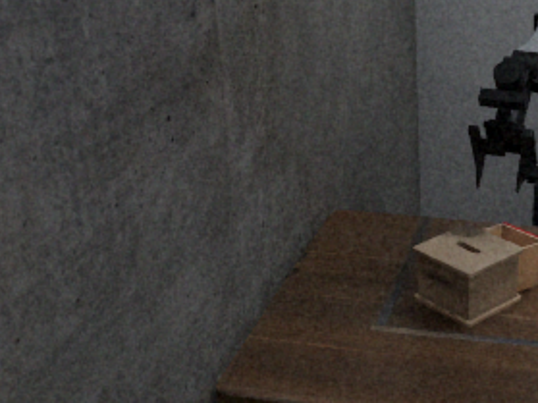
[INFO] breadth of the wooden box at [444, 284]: 0.19 meters
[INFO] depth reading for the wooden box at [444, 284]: 1.99 meters
